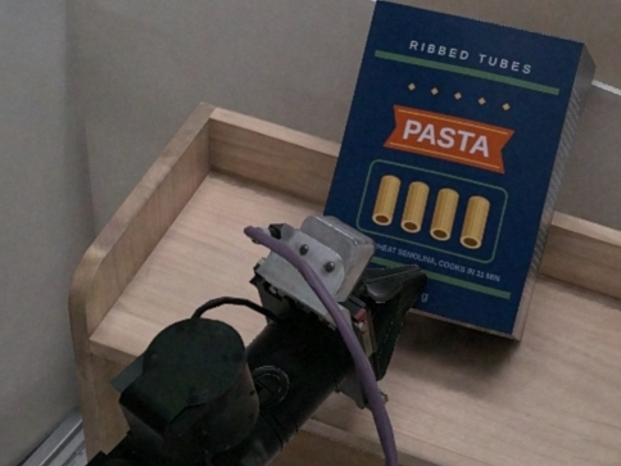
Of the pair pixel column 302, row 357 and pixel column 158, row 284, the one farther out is pixel column 158, row 284.
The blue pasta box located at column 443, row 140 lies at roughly 1.183 m from the camera.
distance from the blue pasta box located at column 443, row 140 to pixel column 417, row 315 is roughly 0.135 m
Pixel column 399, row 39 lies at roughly 1.201 m from the camera.
